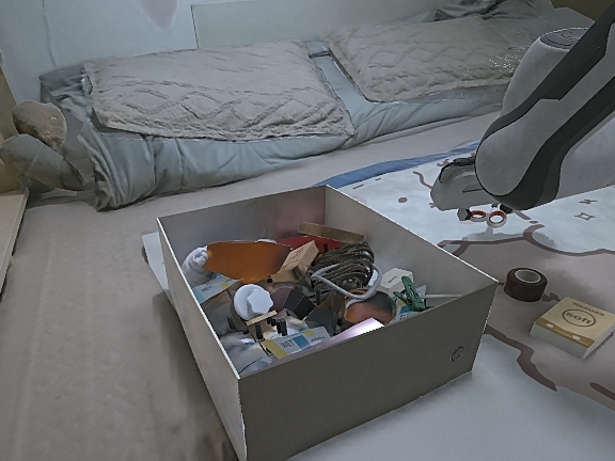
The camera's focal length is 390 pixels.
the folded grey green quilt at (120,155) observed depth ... 861mm
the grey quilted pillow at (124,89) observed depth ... 977mm
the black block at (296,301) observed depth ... 436mm
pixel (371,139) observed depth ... 1249mm
